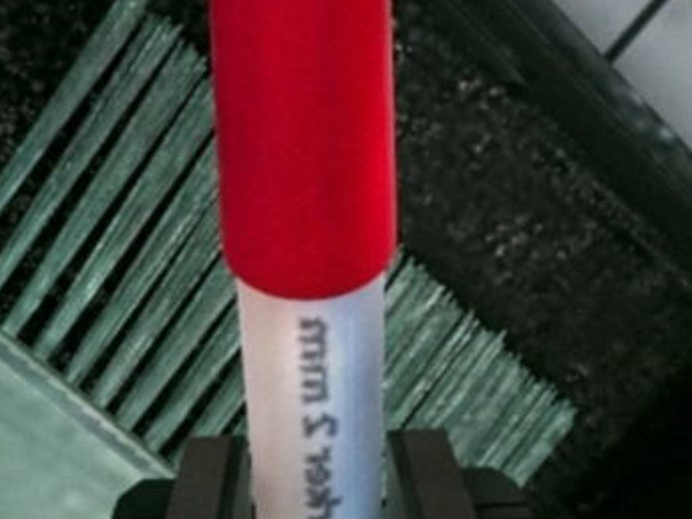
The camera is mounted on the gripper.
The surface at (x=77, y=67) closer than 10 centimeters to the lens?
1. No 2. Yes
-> 1
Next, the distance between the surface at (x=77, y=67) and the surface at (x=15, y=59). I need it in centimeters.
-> 1.3 centimeters
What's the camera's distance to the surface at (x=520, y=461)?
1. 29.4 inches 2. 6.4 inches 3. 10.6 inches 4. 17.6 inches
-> 3
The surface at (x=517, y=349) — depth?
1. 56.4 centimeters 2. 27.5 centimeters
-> 2
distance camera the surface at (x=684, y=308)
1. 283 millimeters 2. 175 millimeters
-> 1
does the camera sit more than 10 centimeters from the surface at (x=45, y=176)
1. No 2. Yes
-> 2
